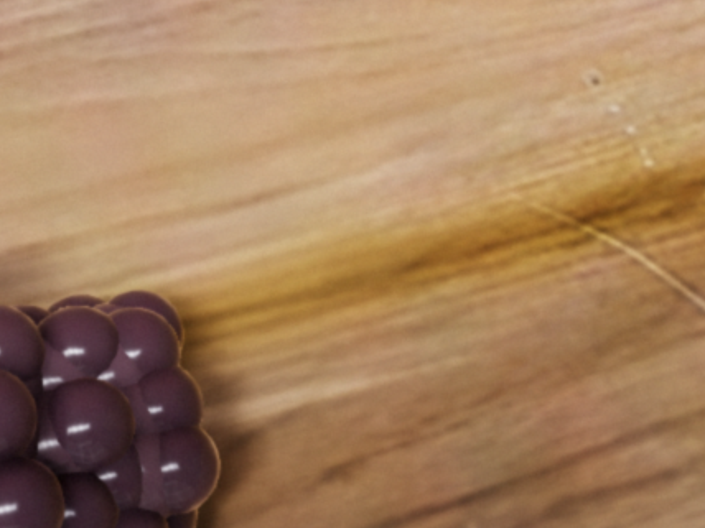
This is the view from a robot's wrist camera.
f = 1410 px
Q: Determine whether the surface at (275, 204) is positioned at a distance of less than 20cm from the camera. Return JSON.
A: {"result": false}
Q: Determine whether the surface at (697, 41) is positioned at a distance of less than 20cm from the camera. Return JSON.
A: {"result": false}
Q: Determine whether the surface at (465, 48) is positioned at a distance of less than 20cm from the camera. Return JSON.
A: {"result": false}
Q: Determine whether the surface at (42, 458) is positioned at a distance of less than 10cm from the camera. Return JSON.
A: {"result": false}
